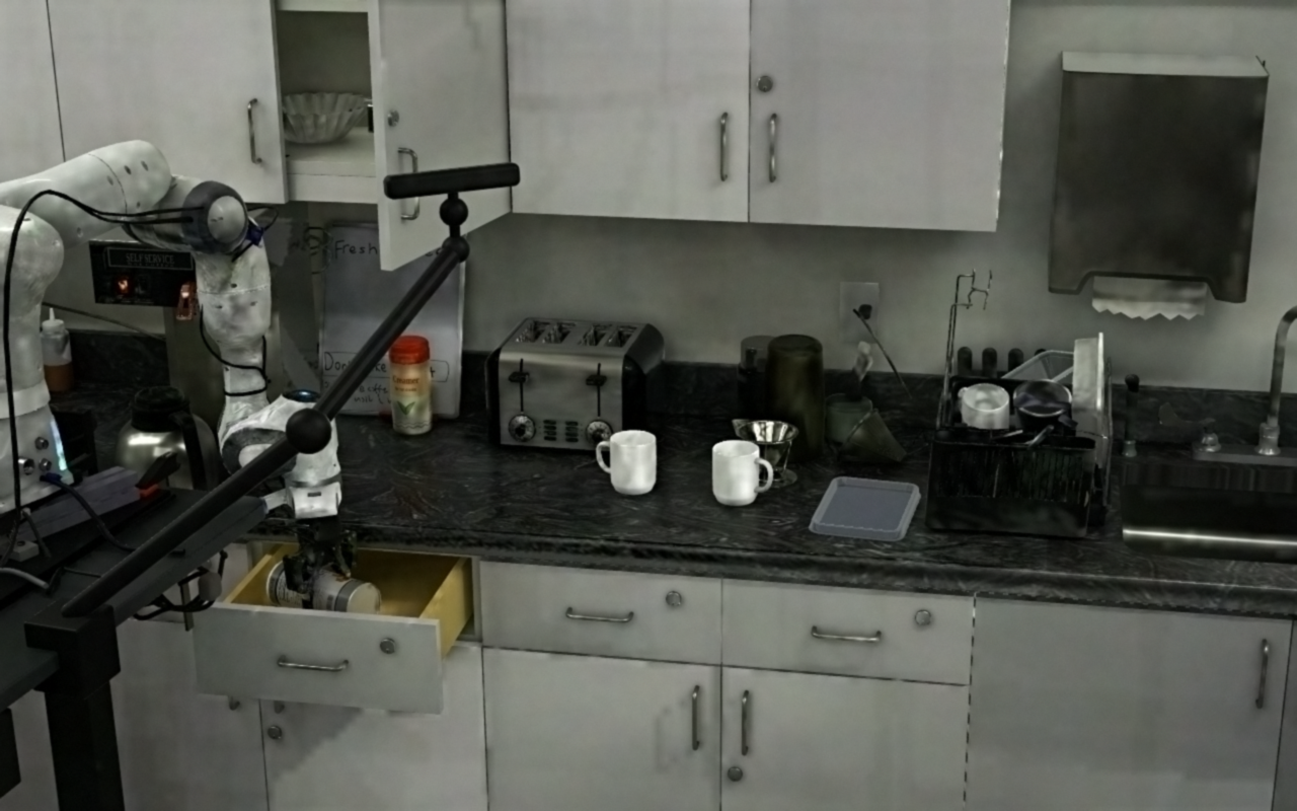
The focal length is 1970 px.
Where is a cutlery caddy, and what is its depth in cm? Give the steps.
Location: (967, 489)
Edge pixels: (929, 472), (1092, 482)
Apparent size = sqrt((1092 - 929)**2 + (482 - 472)**2) = 163 px
Physical size ~ 25.3 cm
Depth = focal length * physical size / apparent size = 1970 * 25.3 / 163 = 305.8 cm
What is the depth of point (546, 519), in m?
3.23
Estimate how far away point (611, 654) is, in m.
3.22
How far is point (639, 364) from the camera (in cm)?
345.1
